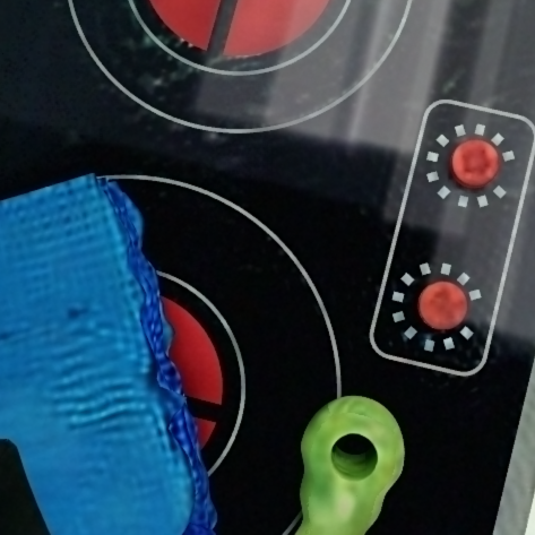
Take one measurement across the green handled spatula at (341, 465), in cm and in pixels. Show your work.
Actual size: about 2.2 cm
Edge pixels: (304, 463), (402, 470)
Size in the image = sqrt((402 - 304)^2 + (470 - 463)^2) = 98 px
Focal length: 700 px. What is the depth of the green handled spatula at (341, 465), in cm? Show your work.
Depth = focal length * actual size / size in the image = 700 * 2.2 / 98 = 15.7 cm
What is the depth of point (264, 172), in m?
0.18
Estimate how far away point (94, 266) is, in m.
0.17
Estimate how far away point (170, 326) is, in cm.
17.3
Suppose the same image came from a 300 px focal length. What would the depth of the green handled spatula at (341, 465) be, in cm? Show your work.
Depth = focal length * actual size / size in the image = 300 * 2.2 / 98 = 6.7 cm
